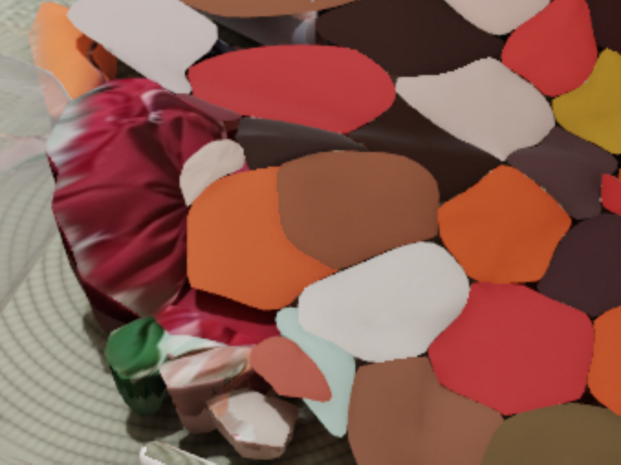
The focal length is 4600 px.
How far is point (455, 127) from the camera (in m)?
1.989
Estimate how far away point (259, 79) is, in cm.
201.5
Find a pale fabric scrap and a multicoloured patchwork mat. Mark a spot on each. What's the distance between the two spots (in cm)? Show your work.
Pale fabric scrap: at (195, 372), depth ≈ 189.2 cm
Multicoloured patchwork mat: at (502, 354), depth ≈ 190.6 cm
Offset in the image plane ≈ 12.8 cm
Depth offset = 190.6 − 189.2 = 1.4 cm
Distance = √(offset in the image plane² + depth offset²) = √(12.8² + 1.4²) = 12.9 cm
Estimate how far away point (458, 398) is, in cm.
189.3
